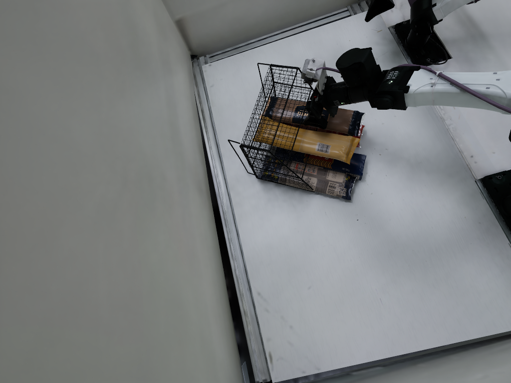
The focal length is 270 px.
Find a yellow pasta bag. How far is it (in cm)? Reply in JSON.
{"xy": [308, 145], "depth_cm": 76.6}
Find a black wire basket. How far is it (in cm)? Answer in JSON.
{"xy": [242, 147], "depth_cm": 69.3}
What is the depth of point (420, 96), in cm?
53.8
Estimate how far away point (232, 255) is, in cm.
85.0
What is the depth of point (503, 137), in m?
0.790
